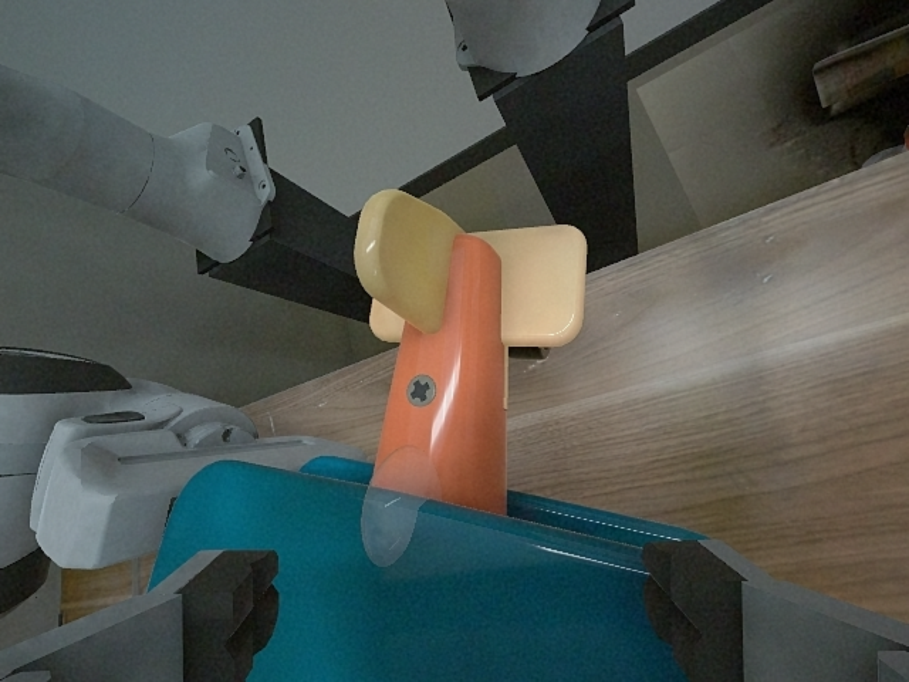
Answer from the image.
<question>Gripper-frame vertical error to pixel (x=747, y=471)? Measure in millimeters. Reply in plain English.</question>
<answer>The gripper's vertical error to pixel (x=747, y=471), expressed in its own frame, is 44 mm down.</answer>
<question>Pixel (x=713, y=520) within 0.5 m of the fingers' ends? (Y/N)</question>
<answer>Y</answer>
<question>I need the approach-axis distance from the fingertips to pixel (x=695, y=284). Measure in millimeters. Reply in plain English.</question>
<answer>Projected onto the approach axis, the distance from the fingertips to pixel (x=695, y=284) comes to 238 mm.</answer>
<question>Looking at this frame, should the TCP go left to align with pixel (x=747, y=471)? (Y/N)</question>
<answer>N</answer>
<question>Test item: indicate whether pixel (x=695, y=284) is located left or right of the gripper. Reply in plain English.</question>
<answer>To bring the tool in line with pixel (x=695, y=284), nudge it right.</answer>
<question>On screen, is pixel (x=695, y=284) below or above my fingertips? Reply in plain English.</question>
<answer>In the image, pixel (x=695, y=284) is above the fingertips.</answer>
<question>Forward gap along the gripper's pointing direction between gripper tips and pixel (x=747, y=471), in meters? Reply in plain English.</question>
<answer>The approach depth from the fingertips to pixel (x=747, y=471) is about 0.206 m.</answer>
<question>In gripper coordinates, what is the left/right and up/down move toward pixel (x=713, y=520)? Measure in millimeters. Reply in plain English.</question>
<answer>The in-plane displacement from the gripper axis to pixel (x=713, y=520) amounts to 196 mm right and 83 mm down.</answer>
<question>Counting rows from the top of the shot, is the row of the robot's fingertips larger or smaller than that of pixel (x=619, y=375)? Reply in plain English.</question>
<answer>The row number is larger for the robot's fingertips.</answer>
